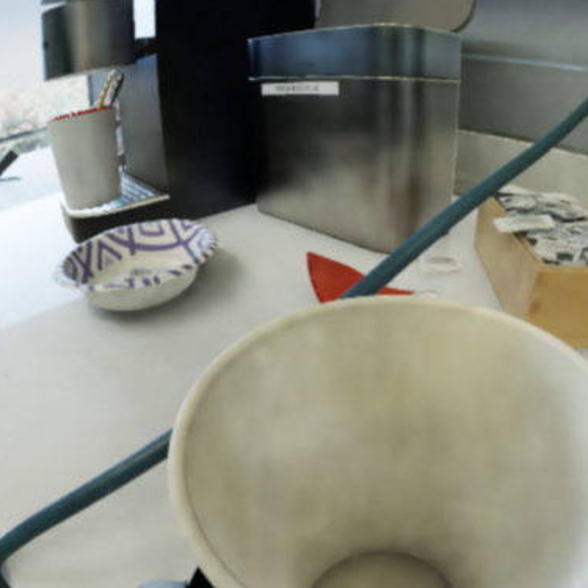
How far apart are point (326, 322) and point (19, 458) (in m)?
0.216

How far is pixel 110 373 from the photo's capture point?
0.276 meters

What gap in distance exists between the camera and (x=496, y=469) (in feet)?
0.357

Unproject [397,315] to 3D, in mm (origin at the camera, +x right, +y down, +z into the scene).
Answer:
(27, 6, 111)

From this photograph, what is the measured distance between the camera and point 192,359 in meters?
0.286

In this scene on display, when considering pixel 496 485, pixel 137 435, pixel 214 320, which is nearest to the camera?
pixel 496 485

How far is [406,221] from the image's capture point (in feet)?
1.289

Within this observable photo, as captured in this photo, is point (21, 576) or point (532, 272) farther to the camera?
point (532, 272)

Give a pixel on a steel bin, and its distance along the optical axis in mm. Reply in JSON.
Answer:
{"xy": [361, 121], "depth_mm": 366}

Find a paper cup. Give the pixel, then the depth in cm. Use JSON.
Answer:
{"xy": [350, 446], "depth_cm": 12.7}

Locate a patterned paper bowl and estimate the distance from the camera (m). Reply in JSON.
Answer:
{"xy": [201, 242], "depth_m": 0.391}

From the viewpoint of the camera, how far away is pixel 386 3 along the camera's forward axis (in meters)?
0.426

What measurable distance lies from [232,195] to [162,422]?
37.4cm

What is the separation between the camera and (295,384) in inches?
4.36

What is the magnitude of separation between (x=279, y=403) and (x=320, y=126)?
356 mm

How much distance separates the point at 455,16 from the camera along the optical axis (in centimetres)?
36.4

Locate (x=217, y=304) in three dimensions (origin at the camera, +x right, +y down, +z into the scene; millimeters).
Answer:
(-62, 9, 347)

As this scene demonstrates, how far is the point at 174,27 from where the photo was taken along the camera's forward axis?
0.416 metres

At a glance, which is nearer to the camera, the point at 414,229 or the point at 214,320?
the point at 214,320

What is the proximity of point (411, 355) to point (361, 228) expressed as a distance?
1.028 feet
